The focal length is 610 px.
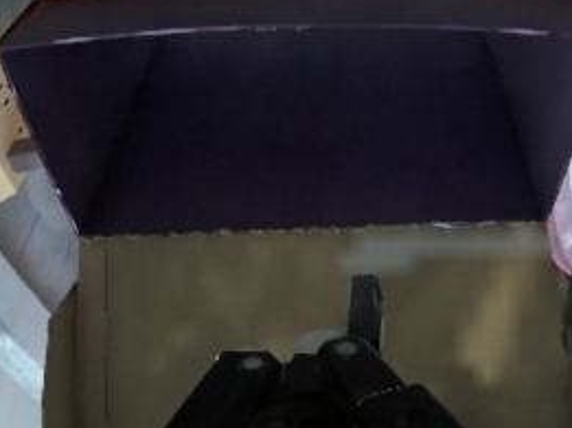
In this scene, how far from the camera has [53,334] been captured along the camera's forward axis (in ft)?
0.85

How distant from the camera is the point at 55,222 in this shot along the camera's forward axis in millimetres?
581

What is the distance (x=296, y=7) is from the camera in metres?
0.21

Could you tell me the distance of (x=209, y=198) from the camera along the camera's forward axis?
294 millimetres

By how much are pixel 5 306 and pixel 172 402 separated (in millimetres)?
244

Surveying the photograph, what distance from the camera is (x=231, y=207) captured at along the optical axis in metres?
0.29

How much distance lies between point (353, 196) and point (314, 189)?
0.063 ft

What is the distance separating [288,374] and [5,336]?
39.5cm

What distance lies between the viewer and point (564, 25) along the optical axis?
188 millimetres

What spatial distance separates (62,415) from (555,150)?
0.24 m

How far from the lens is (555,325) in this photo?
9.54 inches

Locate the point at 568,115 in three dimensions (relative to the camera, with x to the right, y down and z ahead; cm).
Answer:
(11.1, -4.1, 22.3)

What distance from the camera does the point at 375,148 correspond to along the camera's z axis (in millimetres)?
302

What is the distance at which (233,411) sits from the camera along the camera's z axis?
101 millimetres

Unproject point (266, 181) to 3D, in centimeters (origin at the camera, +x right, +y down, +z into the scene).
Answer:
(-1.0, -1.6, 29.6)

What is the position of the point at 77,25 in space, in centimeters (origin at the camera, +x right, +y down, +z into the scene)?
(-8.0, -7.1, 21.6)
